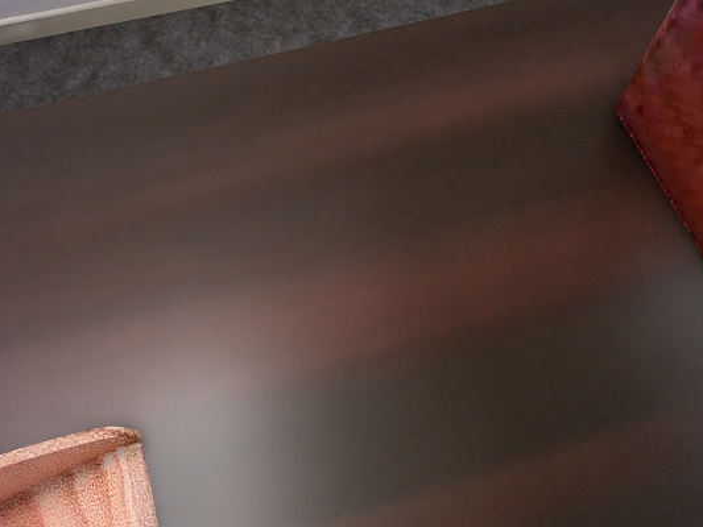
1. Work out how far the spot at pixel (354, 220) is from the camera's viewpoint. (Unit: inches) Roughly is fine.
Approximately 17 inches.
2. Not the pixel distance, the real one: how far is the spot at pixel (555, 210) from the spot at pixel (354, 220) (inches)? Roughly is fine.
Approximately 5 inches.
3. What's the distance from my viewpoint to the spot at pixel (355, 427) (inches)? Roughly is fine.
Its depth is about 15 inches.
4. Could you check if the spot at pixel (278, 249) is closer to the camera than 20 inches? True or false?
true
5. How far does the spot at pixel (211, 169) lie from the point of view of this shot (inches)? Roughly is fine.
Close to 18 inches.
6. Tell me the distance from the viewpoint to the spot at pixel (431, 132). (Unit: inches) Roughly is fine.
It's roughly 18 inches from the lens.
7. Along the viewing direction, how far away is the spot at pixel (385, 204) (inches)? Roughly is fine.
About 17 inches from the camera.
